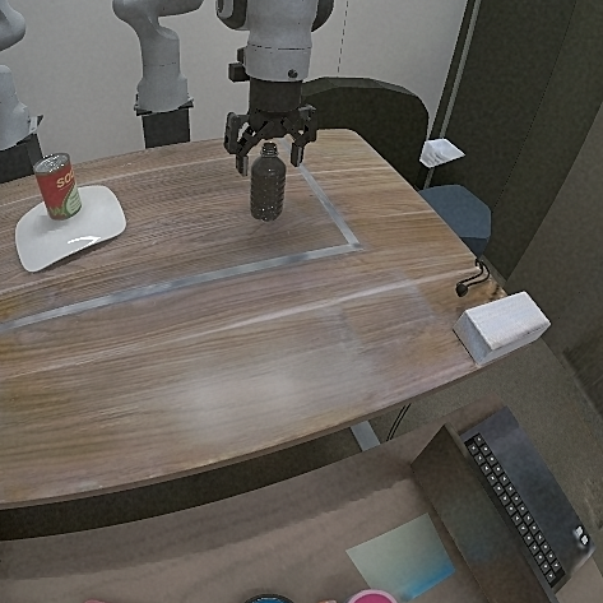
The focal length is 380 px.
The soup can at 47,172 lies at roughly 49.1 centimeters from the camera.
Seen from the camera, the spot at 537,33 lies at a depth of 121.9 centimeters.
The spot at 408,547 and the plastic bottle at 270,165 differ in depth, and the closer of them is the spot at 408,547.
